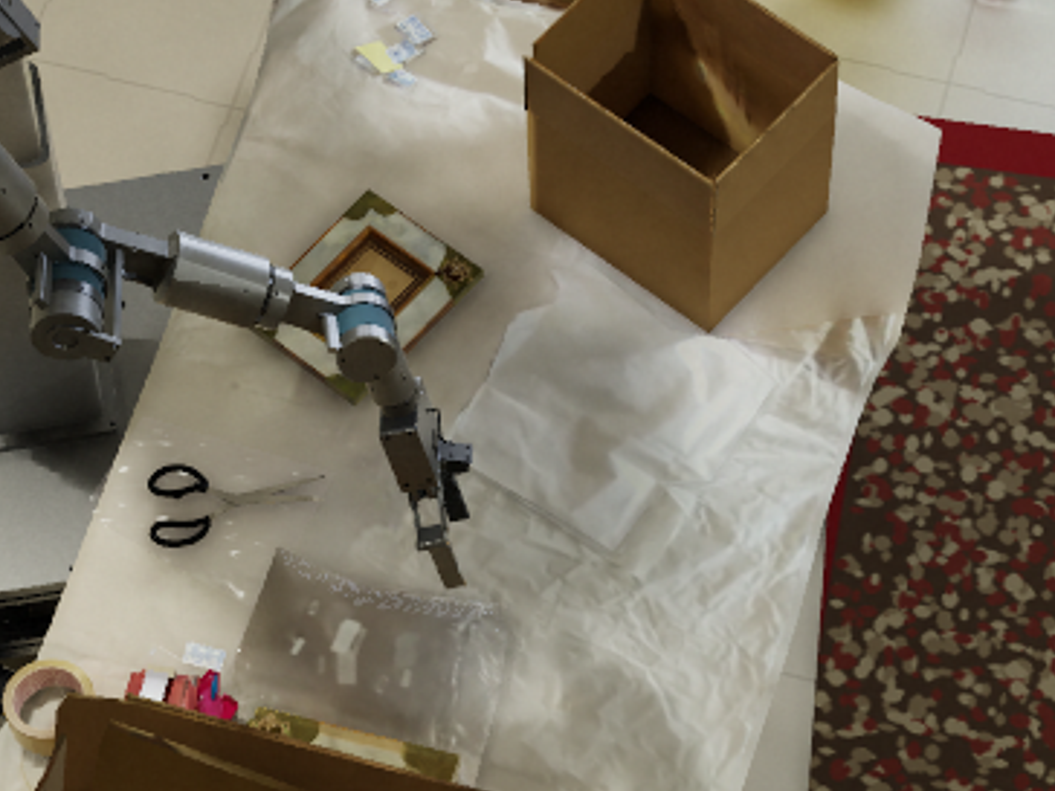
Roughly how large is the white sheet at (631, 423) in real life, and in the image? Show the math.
True span ≈ 29.1 cm
Endpoints: (501, 345), (715, 473)
Span in the image = √((715 − 501)² + (473 − 345)²) = 249 px
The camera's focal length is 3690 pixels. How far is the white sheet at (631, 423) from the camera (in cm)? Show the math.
Depth = focal length × true span / span in the image = 3690 × 29.1 / 249 = 431.2 cm
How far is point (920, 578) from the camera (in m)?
4.62
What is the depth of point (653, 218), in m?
4.09
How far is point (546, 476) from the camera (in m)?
4.14
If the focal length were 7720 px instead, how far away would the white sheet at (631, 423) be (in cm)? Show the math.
Depth = focal length × true span / span in the image = 7720 × 29.1 / 249 = 902.2 cm
